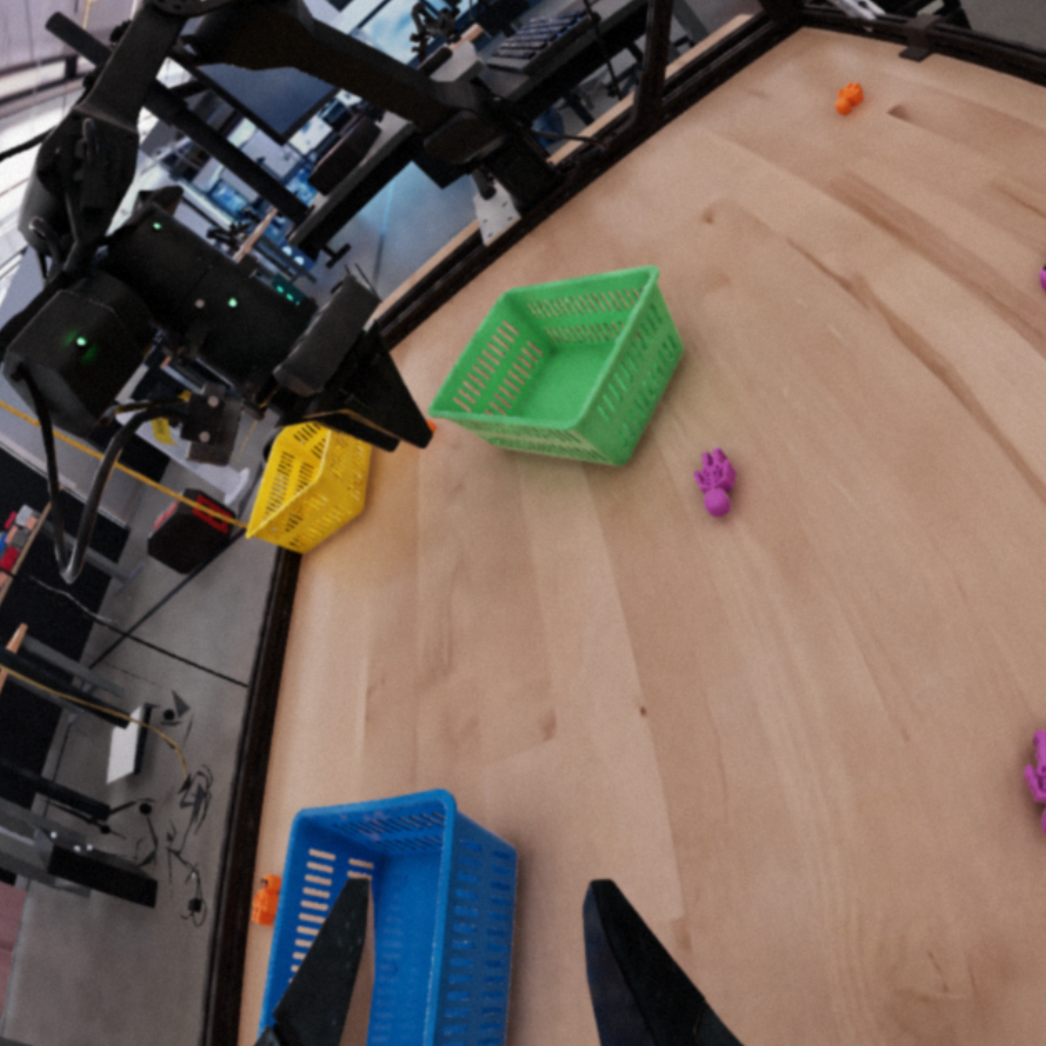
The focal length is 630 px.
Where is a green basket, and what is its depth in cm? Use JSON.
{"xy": [609, 411], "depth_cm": 32.4}
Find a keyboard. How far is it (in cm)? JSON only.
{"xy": [523, 61], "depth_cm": 84.7}
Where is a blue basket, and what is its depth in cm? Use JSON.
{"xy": [438, 954], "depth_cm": 18.2}
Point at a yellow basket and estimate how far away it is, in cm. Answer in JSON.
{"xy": [330, 502], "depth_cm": 53.8}
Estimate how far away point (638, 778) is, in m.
0.235
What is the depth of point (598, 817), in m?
0.237
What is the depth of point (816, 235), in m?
0.321
